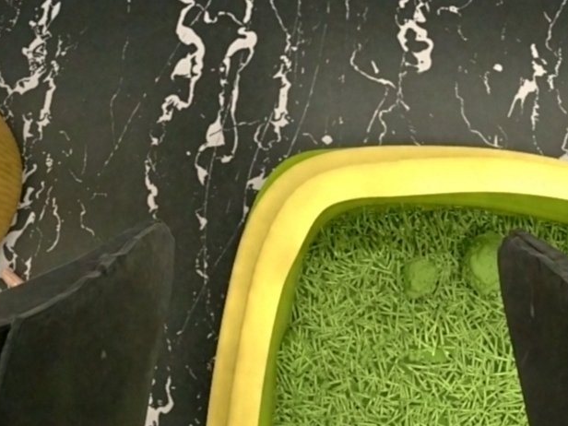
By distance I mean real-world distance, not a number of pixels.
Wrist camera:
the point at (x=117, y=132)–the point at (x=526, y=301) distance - 14.5 inches.
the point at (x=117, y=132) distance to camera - 17.3 inches.
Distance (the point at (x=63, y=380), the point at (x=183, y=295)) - 12.6 inches.
